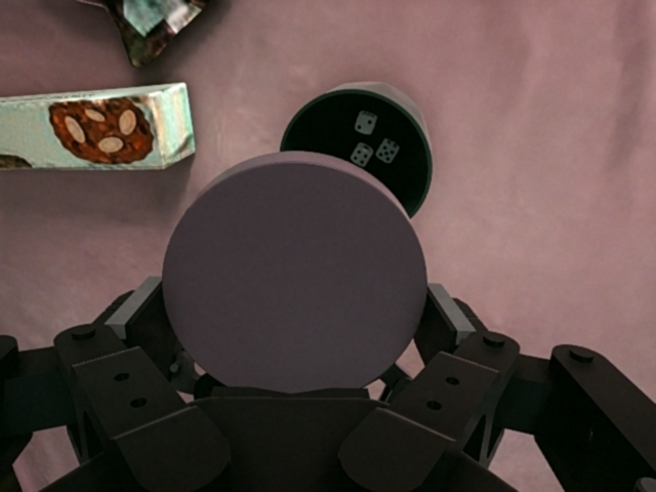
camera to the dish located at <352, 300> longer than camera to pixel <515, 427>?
yes
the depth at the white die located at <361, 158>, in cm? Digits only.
27.2
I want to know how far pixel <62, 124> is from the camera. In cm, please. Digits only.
28.0
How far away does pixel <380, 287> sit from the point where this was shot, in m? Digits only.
0.135
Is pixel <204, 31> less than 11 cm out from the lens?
no
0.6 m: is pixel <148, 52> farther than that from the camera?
no
